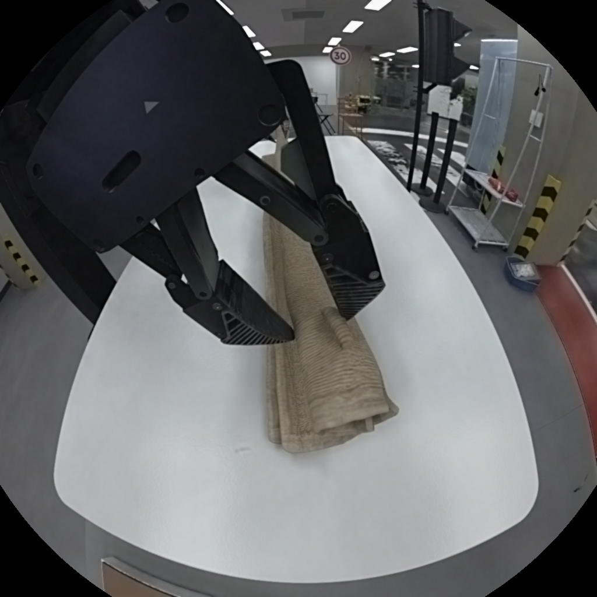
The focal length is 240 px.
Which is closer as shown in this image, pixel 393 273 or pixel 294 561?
pixel 294 561

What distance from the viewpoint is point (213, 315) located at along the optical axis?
0.118 metres

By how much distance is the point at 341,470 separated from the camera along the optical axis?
6.81 inches

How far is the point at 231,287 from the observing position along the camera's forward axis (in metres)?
0.122

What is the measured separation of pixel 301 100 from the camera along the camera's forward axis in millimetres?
53

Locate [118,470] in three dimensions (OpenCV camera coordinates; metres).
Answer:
(-0.197, 0.188, 0.165)

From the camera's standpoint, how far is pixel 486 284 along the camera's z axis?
4.283ft

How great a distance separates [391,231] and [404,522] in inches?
15.83

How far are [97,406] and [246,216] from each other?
1.339 feet

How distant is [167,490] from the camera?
159 mm

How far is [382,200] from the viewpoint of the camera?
45.3 cm

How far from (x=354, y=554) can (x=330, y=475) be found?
0.083m

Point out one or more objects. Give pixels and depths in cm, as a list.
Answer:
- rack (483, 232): 140.1 cm
- blue bin (522, 282): 120.6 cm

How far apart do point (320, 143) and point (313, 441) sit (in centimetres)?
19.4

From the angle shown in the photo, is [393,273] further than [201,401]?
Yes

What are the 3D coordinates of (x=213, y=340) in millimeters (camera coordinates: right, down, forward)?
(-100, 50, 270)

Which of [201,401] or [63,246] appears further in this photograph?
[63,246]

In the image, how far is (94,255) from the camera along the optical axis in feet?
2.163
